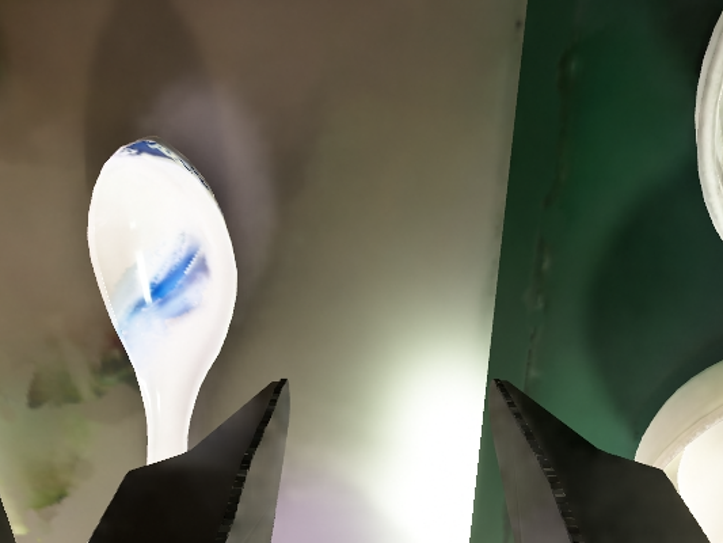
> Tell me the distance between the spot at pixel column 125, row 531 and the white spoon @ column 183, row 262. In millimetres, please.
113 millimetres
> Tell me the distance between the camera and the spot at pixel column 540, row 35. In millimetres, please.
188 millimetres
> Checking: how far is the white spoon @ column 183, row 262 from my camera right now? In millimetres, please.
173 millimetres
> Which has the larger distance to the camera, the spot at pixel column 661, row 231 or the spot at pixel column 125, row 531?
the spot at pixel column 661, row 231
